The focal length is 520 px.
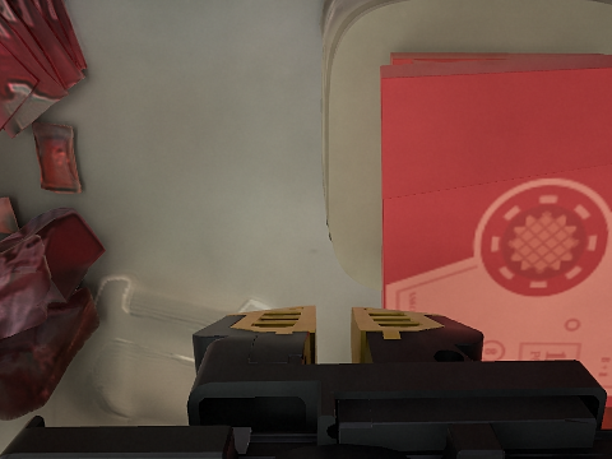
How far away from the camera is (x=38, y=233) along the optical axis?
2.300ft

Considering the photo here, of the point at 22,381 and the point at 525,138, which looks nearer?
the point at 525,138

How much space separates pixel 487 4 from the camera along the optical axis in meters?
0.340

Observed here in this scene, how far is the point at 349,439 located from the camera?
8.0cm

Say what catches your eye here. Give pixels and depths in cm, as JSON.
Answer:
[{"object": "crumpled packaging", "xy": [8, 291], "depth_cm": 66.7}, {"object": "red packet", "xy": [60, 180], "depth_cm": 73.8}]

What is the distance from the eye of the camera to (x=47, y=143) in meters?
0.715

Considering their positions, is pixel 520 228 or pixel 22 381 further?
pixel 22 381

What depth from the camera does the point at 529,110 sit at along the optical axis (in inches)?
7.78

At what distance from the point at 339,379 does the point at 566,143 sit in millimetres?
161

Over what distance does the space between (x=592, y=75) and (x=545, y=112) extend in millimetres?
21

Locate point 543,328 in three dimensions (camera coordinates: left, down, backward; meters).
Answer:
(-0.110, 0.046, -0.234)

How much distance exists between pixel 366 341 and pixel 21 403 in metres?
0.859

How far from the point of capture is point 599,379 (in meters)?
0.240

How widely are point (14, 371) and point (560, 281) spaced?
31.41 inches

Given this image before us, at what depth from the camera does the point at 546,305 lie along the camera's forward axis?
0.229 metres

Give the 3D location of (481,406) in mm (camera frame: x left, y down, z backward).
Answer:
(-28, 28, -82)

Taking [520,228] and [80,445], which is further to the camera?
[520,228]

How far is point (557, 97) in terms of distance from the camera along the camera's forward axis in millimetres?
195
